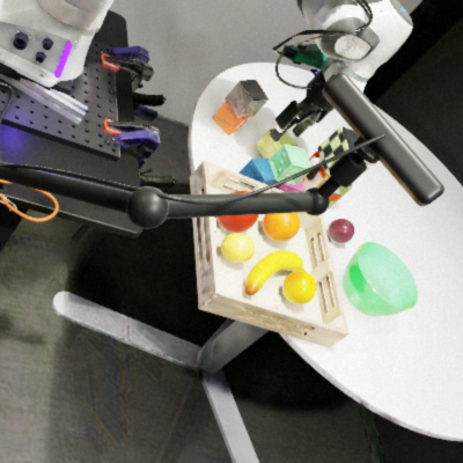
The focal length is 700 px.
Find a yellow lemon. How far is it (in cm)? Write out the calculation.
Pixel: (244, 250)
Edge pixels: (221, 247), (254, 247)
Apparent size = 254 - 221 = 33 px
Actual size ≈ 5.9 cm
Distance = focal length × actual size / apparent size = 700 × 5.9 / 33 = 125.2 cm
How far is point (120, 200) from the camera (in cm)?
69.5
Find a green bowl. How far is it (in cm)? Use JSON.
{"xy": [377, 273], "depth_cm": 142.6}
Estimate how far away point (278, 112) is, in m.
1.659
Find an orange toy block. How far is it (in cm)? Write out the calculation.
Pixel: (228, 120)
Edge pixels: (218, 109), (240, 127)
Apparent size = √((240 - 218)² + (127 - 109)²) = 28 px
Actual size ≈ 6.1 cm
Distance = focal length × actual size / apparent size = 700 × 6.1 / 28 = 152.5 cm
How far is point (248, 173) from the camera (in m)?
1.399
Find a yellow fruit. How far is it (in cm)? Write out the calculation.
Pixel: (298, 283)
Edge pixels: (299, 270), (299, 304)
Apparent size = 304 - 270 = 34 px
Actual size ≈ 6.0 cm
Distance = focal length × actual size / apparent size = 700 × 6.0 / 34 = 123.5 cm
